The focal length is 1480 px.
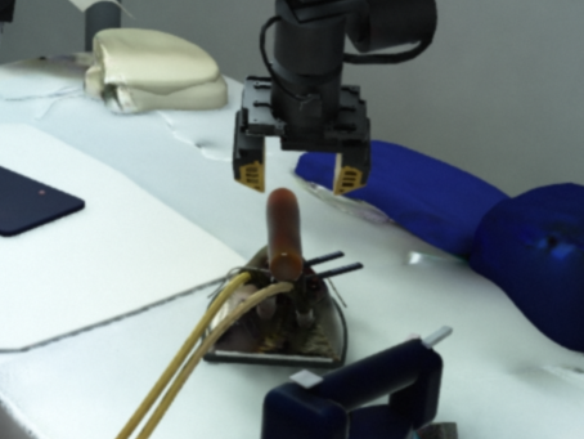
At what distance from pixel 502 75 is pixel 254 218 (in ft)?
2.615

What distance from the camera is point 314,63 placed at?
115.7 cm

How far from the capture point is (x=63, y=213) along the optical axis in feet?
5.120

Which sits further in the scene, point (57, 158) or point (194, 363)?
point (57, 158)

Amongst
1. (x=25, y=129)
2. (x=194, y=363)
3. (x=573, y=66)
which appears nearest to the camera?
(x=194, y=363)

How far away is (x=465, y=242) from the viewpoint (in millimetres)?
1561

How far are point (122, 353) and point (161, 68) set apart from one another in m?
0.657

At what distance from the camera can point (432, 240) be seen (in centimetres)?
157.5

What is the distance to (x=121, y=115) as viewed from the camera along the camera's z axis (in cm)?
187.0

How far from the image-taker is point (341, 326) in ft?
4.481

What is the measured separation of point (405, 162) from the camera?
1.706 meters

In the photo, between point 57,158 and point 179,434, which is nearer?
point 179,434

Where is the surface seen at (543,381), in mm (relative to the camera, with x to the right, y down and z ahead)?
(226, 146, 1325)

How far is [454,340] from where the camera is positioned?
138.5cm

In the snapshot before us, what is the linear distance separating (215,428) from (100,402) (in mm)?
101

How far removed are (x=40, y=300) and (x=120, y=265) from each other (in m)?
0.106

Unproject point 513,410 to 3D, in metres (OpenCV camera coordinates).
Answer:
(0.192, 0.165, 1.276)

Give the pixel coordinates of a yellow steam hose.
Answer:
[129, 428]
